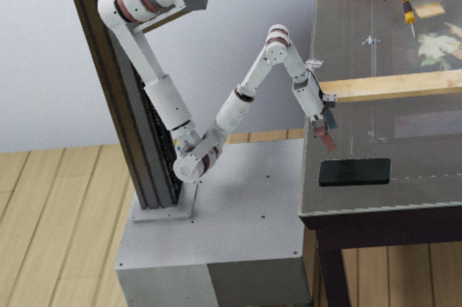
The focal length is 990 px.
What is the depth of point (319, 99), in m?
2.297
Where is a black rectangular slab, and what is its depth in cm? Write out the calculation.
Pixel: (355, 169)
Opposite edges: (319, 173), (390, 170)
Span in the image = √((390 - 319)² + (173 - 170)²) = 71 px
True span ≈ 17.4 cm
Distance = focal length · true span / span in the image = 990 · 17.4 / 71 = 242.6 cm
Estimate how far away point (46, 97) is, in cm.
394.4
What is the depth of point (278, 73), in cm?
382.1
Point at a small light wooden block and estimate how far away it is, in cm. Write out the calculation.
Pixel: (418, 11)
Opposite edges: (416, 13), (441, 7)
Span in the image = √((441 - 416)² + (13 - 7)²) = 26 px
True span ≈ 7.8 cm
Distance = focal length · true span / span in the image = 990 · 7.8 / 26 = 297.0 cm
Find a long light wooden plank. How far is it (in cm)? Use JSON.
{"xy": [414, 81], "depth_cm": 266.3}
